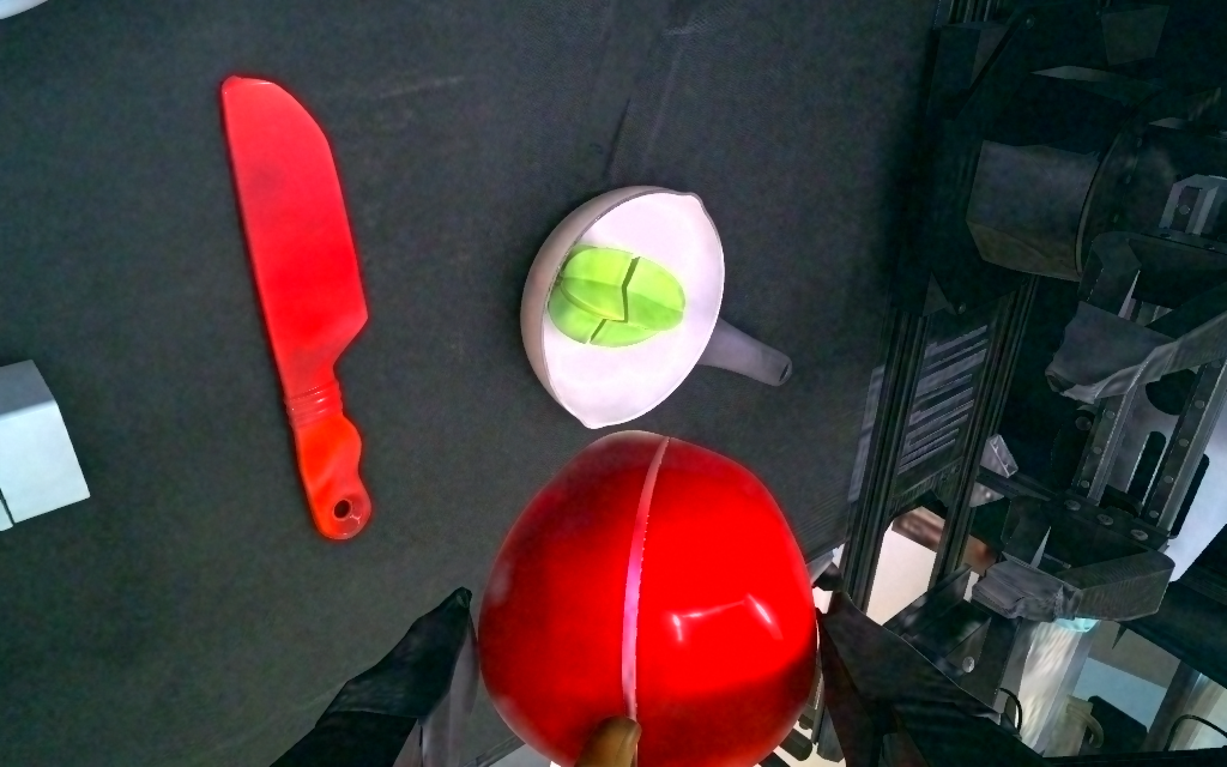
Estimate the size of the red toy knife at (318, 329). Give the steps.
Real span ≈ 19.4 cm
Opposite edges: (265, 80), (361, 529)
Span in pixels = √((361 − 265)² + (529 − 80)²) = 459 px
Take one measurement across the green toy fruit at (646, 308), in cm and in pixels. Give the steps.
Real span ≈ 4.4 cm
Opposite edges: (627, 346), (667, 270)
Span in pixels = √((667 − 627)² + (346 − 270)²) = 86 px
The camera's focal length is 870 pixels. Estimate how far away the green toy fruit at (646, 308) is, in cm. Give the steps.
Depth = focal length × real span ÷ span in pixels = 870 × 4.4 ÷ 86 = 44.5 cm
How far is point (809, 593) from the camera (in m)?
0.13
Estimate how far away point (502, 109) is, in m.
0.37
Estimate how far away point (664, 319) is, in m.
0.42
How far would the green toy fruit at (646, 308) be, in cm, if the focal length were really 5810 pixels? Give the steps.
Depth = focal length × real span ÷ span in pixels = 5810 × 4.4 ÷ 86 = 297.3 cm
